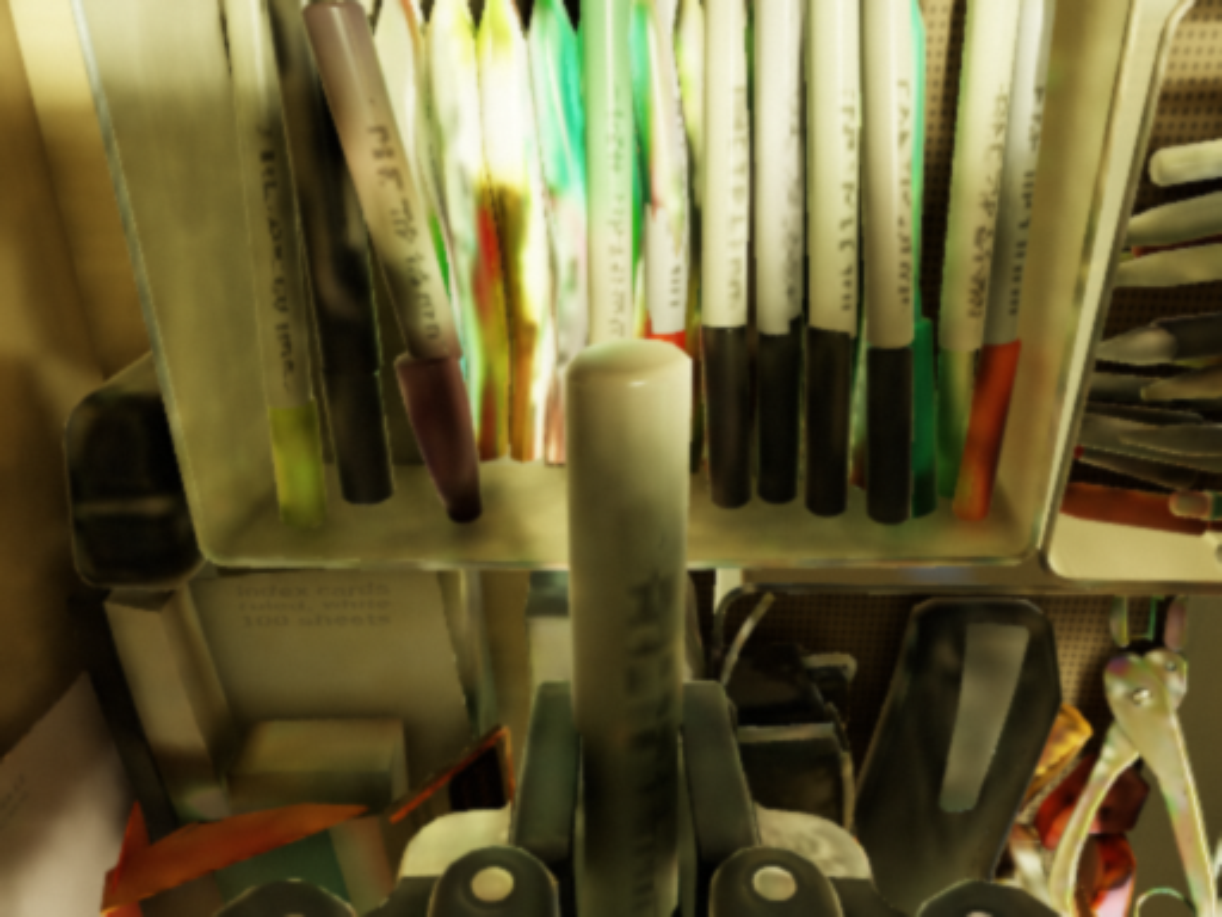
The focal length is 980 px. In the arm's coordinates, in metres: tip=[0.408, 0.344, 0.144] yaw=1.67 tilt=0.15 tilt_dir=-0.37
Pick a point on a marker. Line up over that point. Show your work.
Marker: at (994, 15)
Where the gripper would land: (655, 388)
Offset right in the image ≈ 0.072 m
Offset up in the image ≈ 0.094 m
Image right, in the arm's axes = (cos(yaw), sin(yaw)) = (cos(1.67), sin(1.67)) = (-0.099, 0.995)
Image up, in the arm's axes = (-sin(yaw), cos(yaw)) = (-0.995, -0.099)
Move = offset right × image right + offset up × image up = 0.072 × (-0.099, 0.995) + 0.094 × (-0.995, -0.099) = (-0.101, 0.062) m
New position = tip + move = (0.408, 0.344) + (-0.101, 0.062) = (0.307, 0.406) m
Distance to move = √((-0.101)² + 0.062²) = 0.119 m
Lined up before moving (within 0.02 m)? 0.119 ≥ 0.02, so no
